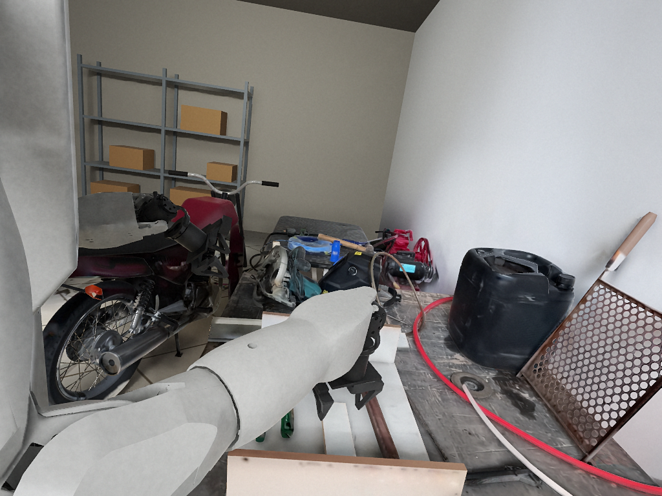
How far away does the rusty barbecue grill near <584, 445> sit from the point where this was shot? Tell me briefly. The rusty barbecue grill near <584, 445> sits about 87.5 cm away.
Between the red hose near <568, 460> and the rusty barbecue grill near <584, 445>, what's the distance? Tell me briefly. Estimated: 6.7 cm.
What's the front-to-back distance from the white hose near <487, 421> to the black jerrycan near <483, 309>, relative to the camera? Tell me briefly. The black jerrycan near <483, 309> is 23.0 cm farther back.
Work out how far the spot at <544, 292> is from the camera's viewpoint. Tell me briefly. Close to 108.6 cm.
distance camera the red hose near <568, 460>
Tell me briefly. Estimated at 84.6 cm.
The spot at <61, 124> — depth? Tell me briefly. I'd estimate 43.2 cm.
